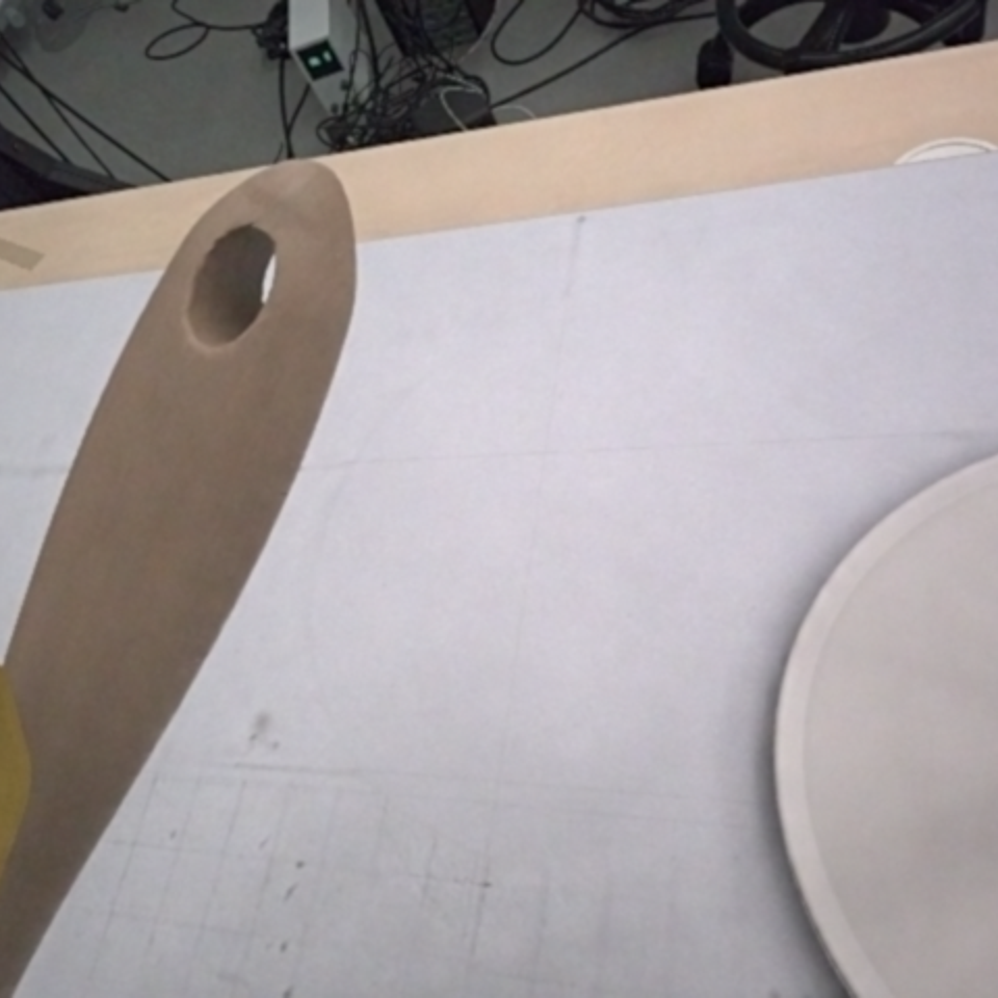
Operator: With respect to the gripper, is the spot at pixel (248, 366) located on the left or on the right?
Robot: left
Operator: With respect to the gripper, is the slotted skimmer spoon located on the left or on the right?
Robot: left
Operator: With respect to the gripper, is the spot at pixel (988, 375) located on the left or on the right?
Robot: right
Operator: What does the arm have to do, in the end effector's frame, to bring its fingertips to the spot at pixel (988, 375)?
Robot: right: 16.4 cm; down: 6.2 cm; forward: 25.5 cm
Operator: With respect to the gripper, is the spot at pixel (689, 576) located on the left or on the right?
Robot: right
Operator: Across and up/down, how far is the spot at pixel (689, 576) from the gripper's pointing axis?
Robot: right: 6.1 cm; down: 12.4 cm
